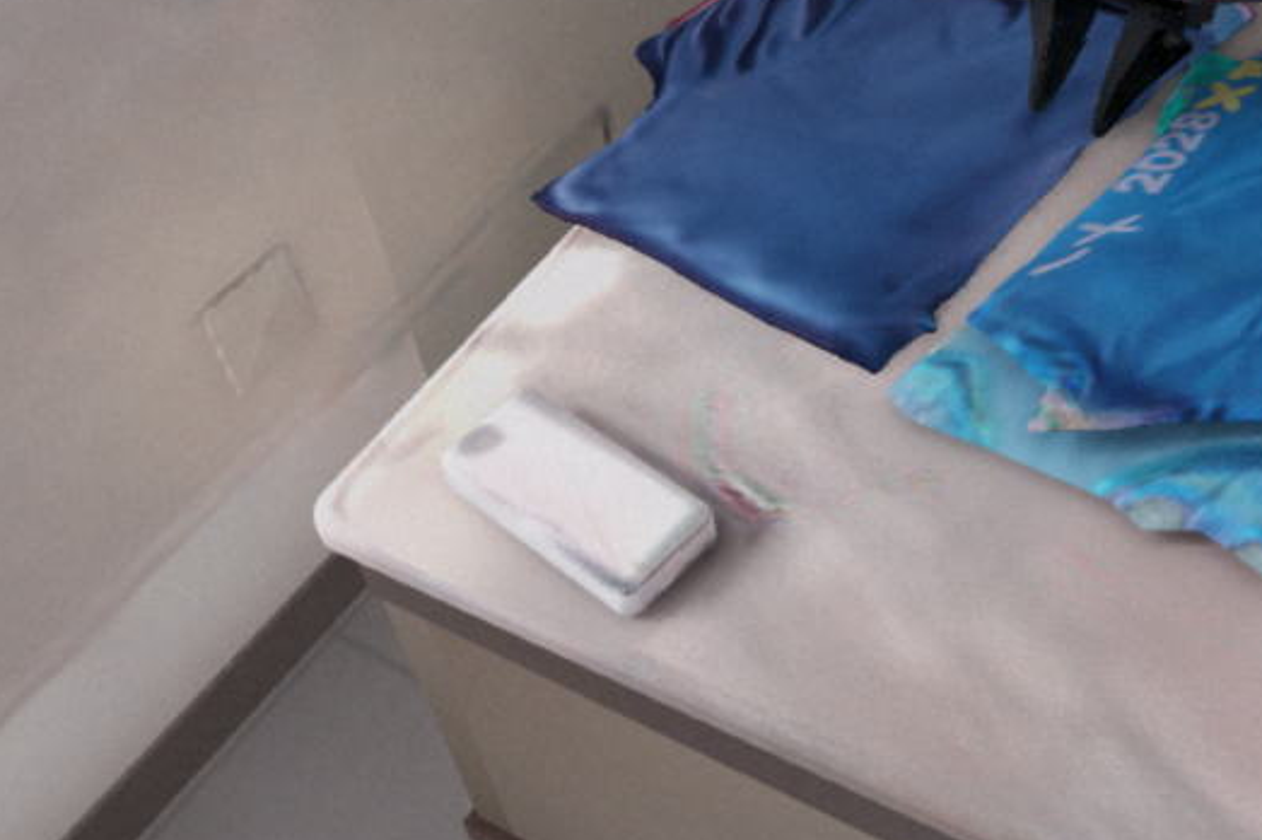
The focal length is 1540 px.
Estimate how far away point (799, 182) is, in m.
0.985
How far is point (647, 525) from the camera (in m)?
0.775
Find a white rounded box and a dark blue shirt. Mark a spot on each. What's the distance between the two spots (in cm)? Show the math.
White rounded box: pixel (628, 529), depth ≈ 77.4 cm
Dark blue shirt: pixel (932, 150), depth ≈ 99.8 cm
Offset across the image ≈ 27.1 cm
Depth offset = 99.8 - 77.4 = 22.4 cm
Total distance = sqrt(offset across the image^2 + depth offset^2) = sqrt(27.1^2 + 22.4^2) = 35.2 cm
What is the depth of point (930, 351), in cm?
86.5
